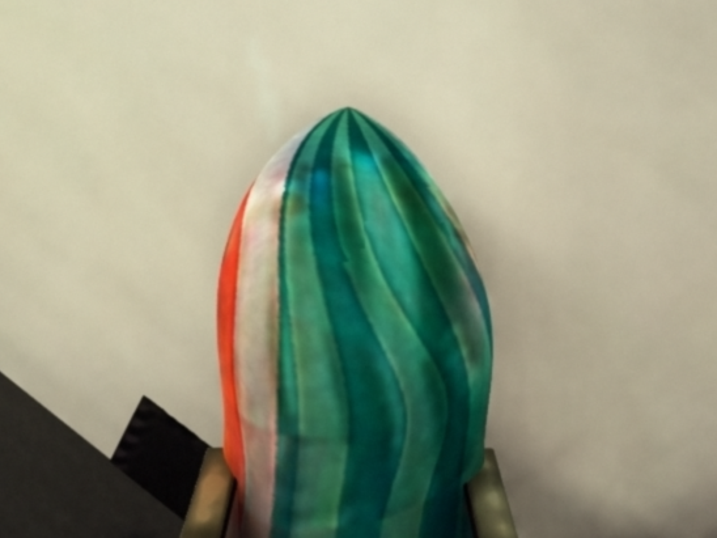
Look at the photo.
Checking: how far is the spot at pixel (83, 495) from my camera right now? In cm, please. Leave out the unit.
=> 145.8
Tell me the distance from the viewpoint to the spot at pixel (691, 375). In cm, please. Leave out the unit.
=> 18.5
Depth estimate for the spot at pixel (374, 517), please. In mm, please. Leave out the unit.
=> 135
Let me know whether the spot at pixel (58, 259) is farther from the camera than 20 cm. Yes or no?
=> Yes.
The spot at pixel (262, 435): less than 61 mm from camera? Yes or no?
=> No.
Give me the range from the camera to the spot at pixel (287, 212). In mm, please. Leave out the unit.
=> 133
